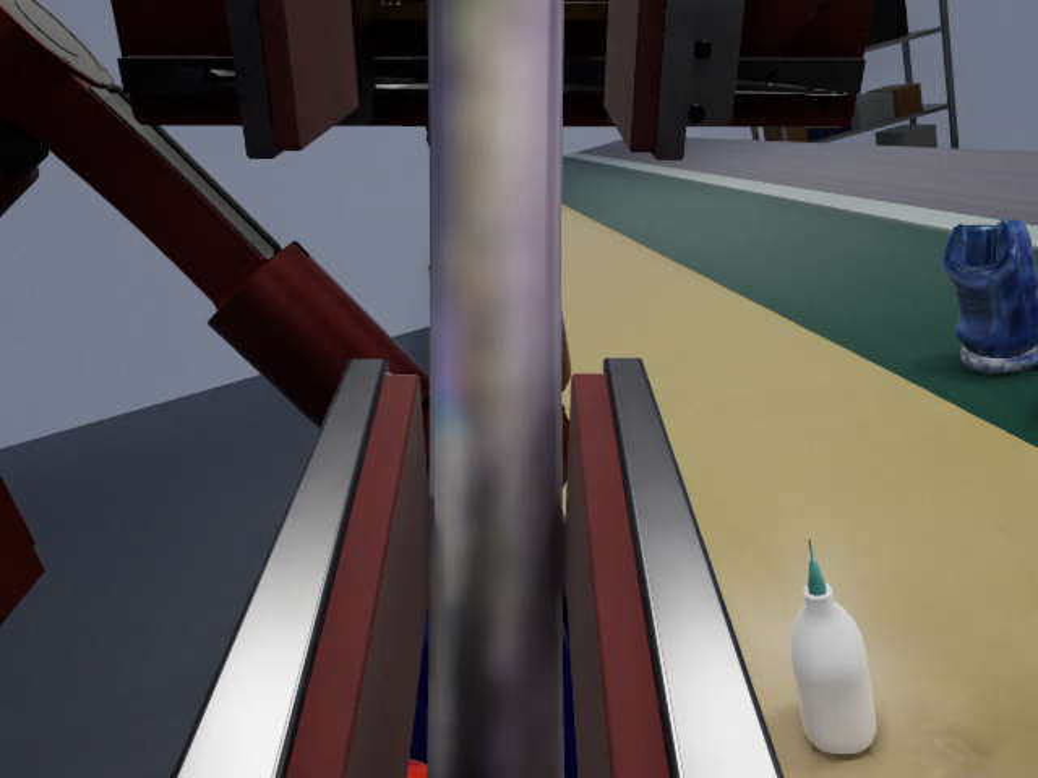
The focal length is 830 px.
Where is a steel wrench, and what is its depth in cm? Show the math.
Location: (506, 208)
Edges: (430, 389), (560, 389)
Size in pixels = 560 - 430 = 130 px
Actual size ≈ 1.3 cm
Depth = focal length * actual size / size in pixels = 830 * 1.3 / 130 = 8.3 cm
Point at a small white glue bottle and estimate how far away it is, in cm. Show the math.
Location: (849, 710)
Edges: (795, 674), (867, 664)
Size in pixels = sqrt((867 - 795)^2 + (674 - 664)^2) = 73 px
Actual size ≈ 3.6 cm
Depth = focal length * actual size / size in pixels = 830 * 3.6 / 73 = 40.9 cm
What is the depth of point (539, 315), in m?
0.083
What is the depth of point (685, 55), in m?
0.099
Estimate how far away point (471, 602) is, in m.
0.083
